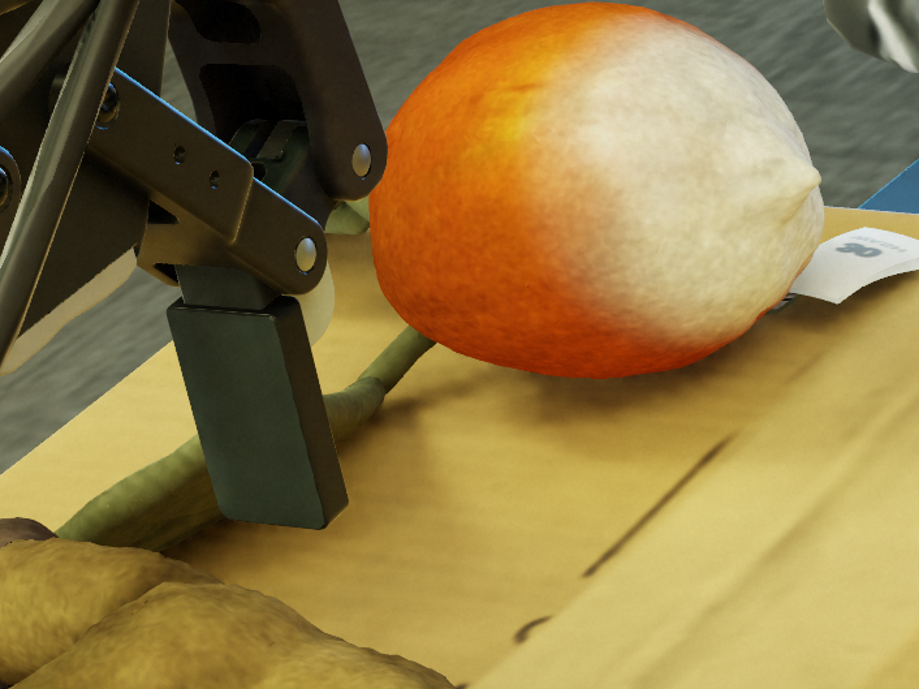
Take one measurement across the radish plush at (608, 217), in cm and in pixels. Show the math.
Real size: about 6.7 cm
Edge pixels: (562, 5), (643, 373)
Size in pixels = sqrt((643 - 562)^2 + (373 - 5)^2) = 377 px
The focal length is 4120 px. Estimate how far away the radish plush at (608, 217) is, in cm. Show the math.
Depth = focal length * real size / size in pixels = 4120 * 6.7 / 377 = 73.2 cm
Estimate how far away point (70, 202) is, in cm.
57.9
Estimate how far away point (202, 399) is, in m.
0.64
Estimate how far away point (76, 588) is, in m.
0.64
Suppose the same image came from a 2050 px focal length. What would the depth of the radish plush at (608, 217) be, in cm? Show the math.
Depth = focal length * real size / size in pixels = 2050 * 6.7 / 377 = 36.4 cm
